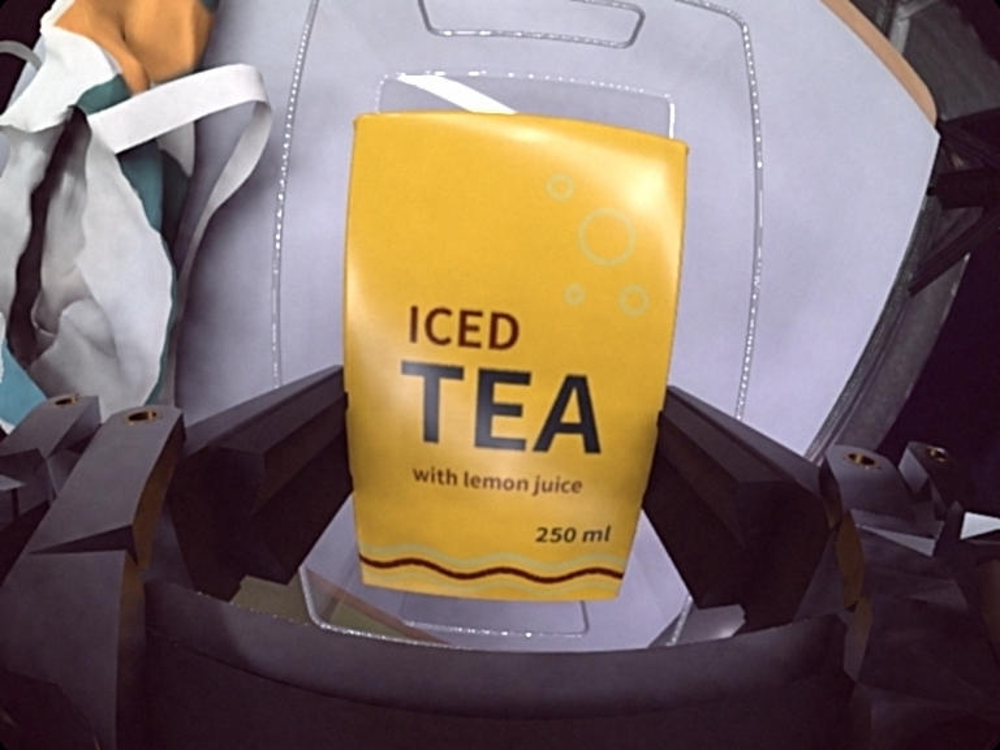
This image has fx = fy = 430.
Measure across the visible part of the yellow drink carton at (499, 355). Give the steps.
True size ≈ 6.2 cm
Edges: (343, 345), (669, 367)
Size in pixels = √((669 - 343)² + (367 - 345)²) = 327 px
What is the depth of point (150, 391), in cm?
16.4
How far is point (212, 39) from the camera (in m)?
0.17
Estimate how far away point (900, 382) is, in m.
0.86
